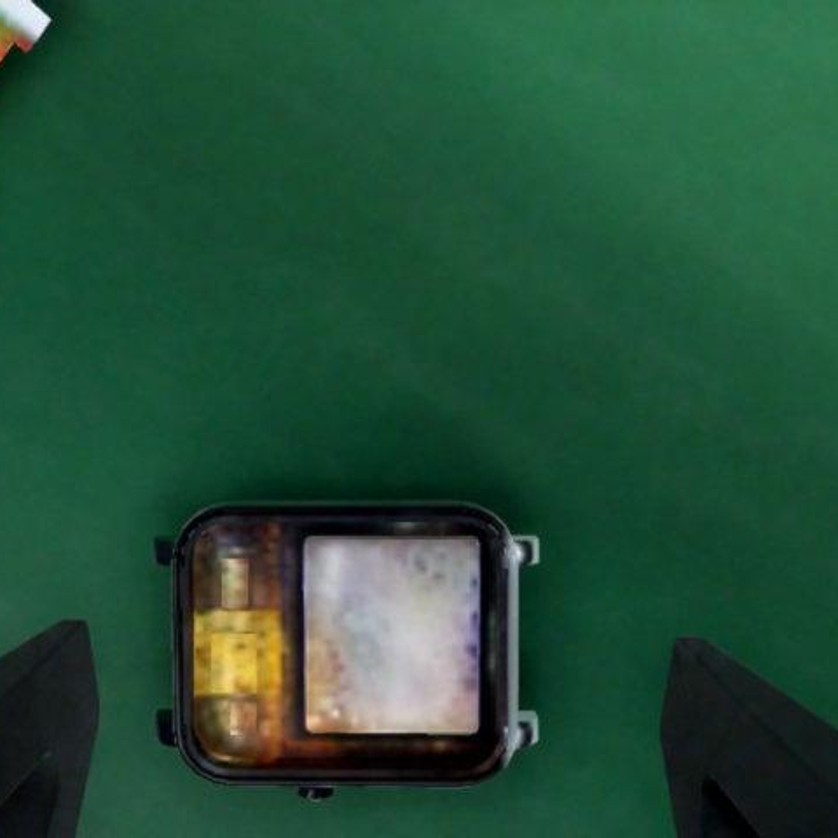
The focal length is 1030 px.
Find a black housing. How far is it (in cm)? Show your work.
Position in the image: (269, 611)
Edges: (172, 650), (518, 650)
Apparent size = 518 - 172 = 346 px
True size ≈ 4.5 cm
Distance = focal length · true size / apparent size = 1030 · 4.5 / 346 = 13.4 cm
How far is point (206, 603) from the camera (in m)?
0.14
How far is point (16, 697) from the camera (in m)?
0.09
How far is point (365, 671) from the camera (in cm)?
13.7
